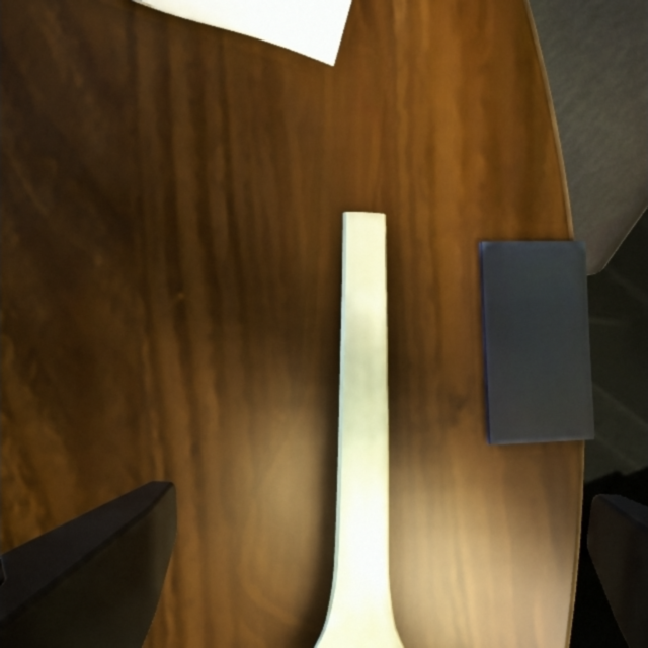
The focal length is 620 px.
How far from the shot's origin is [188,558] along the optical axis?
14.4cm

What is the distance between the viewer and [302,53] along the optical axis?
149 mm

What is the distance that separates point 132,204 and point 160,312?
0.026 metres

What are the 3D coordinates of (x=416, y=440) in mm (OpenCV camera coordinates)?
(23, 28, 151)

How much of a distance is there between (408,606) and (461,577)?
0.048 ft

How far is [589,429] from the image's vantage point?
15.3 centimetres

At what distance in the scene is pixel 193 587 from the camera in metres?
0.143

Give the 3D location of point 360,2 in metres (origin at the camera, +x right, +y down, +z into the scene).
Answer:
(0.009, -0.080, 0.154)

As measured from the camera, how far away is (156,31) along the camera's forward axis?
0.148 m

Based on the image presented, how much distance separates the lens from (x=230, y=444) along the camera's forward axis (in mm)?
146

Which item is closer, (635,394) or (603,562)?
(603,562)

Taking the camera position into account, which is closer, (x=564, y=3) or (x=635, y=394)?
(x=564, y=3)

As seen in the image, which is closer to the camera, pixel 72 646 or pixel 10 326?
pixel 72 646

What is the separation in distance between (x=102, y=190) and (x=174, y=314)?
0.109 feet

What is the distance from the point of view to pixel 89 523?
85 millimetres

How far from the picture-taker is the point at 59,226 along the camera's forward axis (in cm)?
14.3

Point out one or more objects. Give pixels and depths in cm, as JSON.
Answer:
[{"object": "white spoon", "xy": [368, 478], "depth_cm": 13.8}]

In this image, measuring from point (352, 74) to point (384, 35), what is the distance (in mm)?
13
